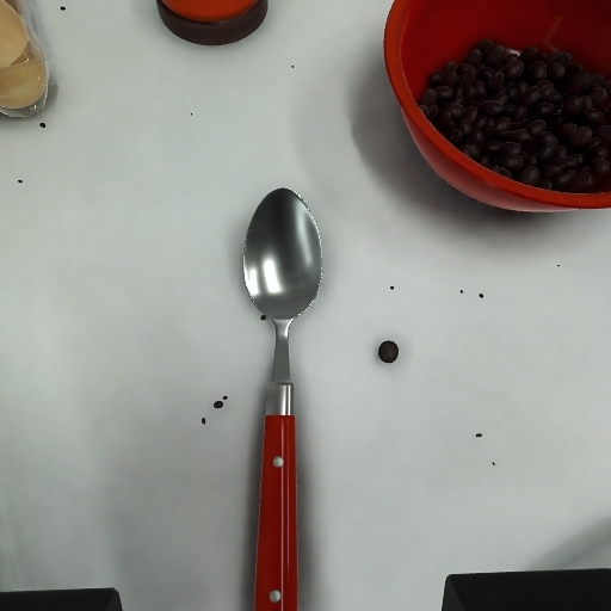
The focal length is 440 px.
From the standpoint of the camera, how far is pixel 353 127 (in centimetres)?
26.0

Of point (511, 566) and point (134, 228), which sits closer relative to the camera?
point (511, 566)

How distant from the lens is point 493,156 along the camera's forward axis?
246 millimetres

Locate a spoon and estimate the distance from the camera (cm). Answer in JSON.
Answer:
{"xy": [285, 235], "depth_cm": 22.2}

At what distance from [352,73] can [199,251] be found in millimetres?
149

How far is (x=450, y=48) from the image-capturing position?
26.1cm

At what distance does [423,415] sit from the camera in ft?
0.69

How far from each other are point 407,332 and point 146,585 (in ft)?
0.53

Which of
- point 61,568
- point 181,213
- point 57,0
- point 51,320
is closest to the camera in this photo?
point 61,568

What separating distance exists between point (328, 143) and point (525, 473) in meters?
0.20

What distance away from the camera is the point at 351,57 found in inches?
10.88

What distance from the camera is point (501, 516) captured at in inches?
7.82

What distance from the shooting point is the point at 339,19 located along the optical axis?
0.29m

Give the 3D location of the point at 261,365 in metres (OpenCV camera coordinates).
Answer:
(-0.021, 0.030, 0.215)

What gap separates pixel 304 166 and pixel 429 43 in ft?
0.33

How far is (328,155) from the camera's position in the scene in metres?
0.25

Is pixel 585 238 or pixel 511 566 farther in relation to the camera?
pixel 585 238

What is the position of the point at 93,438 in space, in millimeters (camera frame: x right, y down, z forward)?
(-97, 61, 202)
